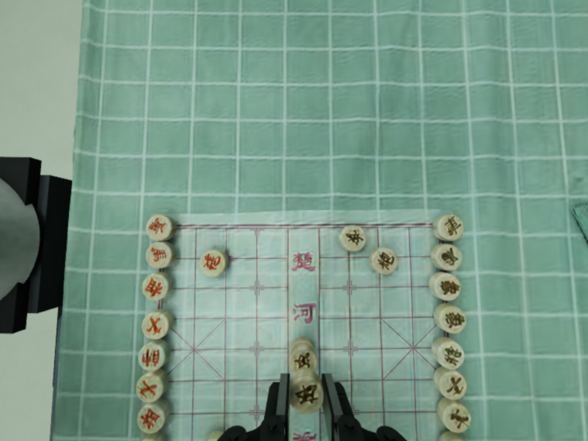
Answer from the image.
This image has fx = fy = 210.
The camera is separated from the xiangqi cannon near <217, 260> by 19 cm.
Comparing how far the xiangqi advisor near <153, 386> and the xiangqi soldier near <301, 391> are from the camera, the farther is the xiangqi advisor.
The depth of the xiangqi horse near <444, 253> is 19 cm.
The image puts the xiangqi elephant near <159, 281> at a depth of 19 cm.
